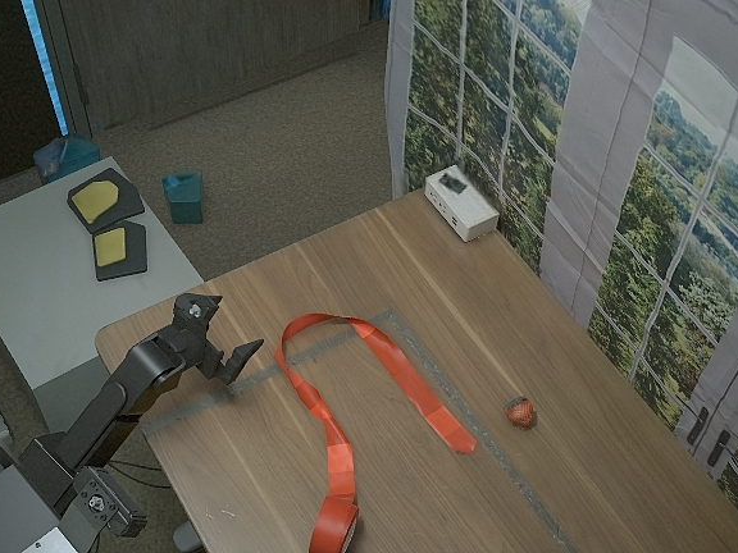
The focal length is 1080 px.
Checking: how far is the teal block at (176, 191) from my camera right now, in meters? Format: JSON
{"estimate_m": 3.04}
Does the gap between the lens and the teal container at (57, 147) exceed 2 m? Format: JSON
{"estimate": true}
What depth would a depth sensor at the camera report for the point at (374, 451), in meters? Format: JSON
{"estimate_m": 1.73}
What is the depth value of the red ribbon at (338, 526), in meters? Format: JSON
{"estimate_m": 1.56}
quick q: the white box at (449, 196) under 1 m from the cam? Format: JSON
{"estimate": false}
